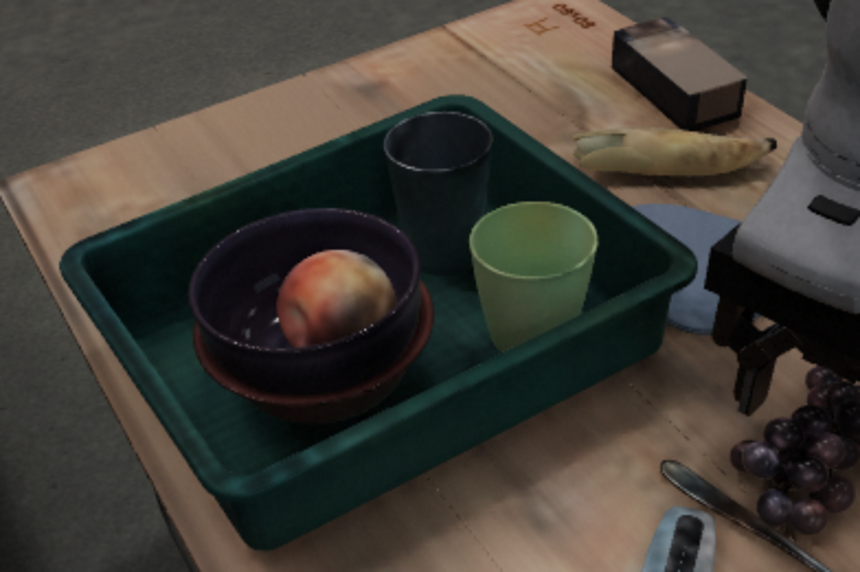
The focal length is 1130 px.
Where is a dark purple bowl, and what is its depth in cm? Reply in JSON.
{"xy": [251, 255], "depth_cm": 75.3}
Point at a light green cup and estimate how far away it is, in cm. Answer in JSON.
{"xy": [547, 279], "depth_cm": 67.6}
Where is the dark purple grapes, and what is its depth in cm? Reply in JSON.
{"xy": [799, 441], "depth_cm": 64.3}
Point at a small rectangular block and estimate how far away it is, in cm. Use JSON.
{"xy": [707, 95], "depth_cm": 89.9}
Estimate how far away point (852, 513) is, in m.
0.640
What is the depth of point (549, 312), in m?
0.700
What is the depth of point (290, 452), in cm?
70.7
